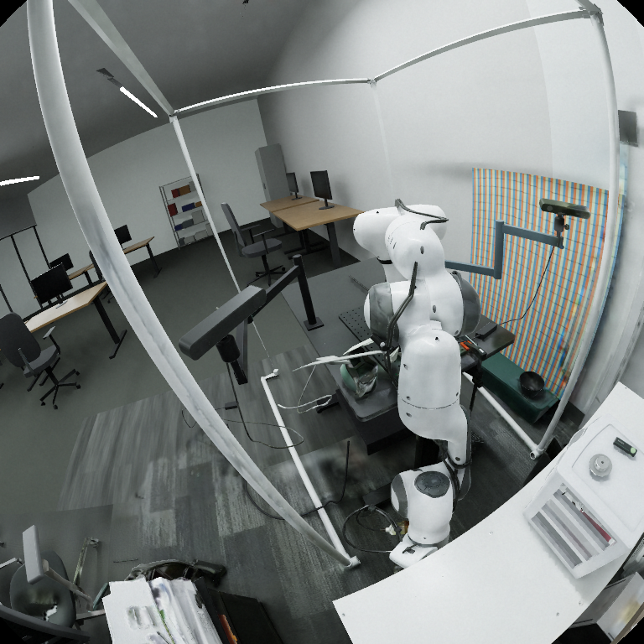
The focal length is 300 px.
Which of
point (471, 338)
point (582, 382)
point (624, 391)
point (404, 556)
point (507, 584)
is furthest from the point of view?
point (582, 382)

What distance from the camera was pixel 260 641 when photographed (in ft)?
1.978

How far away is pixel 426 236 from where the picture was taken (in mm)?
506

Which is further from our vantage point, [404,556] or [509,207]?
[509,207]

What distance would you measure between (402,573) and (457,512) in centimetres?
93.0

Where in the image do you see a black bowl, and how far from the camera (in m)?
[535,386], 1.311 m

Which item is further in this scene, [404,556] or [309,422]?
[309,422]

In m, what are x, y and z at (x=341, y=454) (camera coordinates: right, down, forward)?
(0.104, 0.705, 1.489)

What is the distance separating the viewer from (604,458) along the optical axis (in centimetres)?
27.8

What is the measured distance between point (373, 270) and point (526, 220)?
84.6 centimetres

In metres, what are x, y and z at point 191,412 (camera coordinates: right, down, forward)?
(-0.178, 0.123, 0.372)

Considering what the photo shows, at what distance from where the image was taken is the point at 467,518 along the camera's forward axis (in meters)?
1.024

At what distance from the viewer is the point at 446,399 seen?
1.432ft

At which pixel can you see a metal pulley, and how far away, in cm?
(603, 467), 26.7 cm

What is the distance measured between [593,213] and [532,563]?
1.262 m

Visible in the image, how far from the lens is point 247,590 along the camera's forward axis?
90.3 centimetres

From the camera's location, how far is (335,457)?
1.482 meters

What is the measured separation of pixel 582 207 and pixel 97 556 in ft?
8.694

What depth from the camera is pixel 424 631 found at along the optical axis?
274 mm
